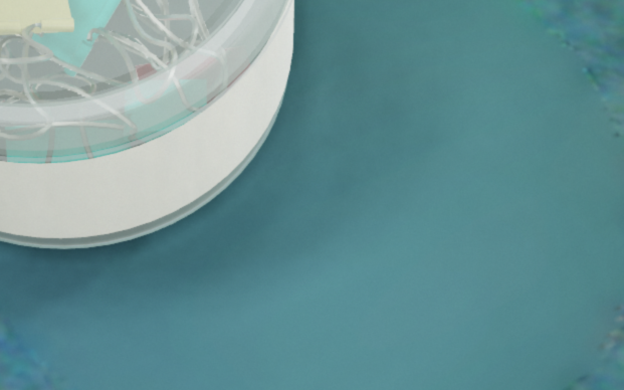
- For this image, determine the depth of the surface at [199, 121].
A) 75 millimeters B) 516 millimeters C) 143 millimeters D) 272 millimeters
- B
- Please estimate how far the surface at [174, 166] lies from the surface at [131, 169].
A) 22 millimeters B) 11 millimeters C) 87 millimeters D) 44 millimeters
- B
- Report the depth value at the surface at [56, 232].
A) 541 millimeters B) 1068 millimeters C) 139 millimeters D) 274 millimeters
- A
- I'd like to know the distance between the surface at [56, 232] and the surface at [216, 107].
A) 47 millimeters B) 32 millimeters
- A
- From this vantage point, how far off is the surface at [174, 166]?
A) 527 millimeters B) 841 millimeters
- A
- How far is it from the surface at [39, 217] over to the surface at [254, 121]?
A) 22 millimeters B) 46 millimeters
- B
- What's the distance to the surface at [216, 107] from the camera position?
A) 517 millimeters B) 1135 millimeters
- A
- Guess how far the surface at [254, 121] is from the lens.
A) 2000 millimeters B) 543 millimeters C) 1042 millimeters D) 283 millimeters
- B
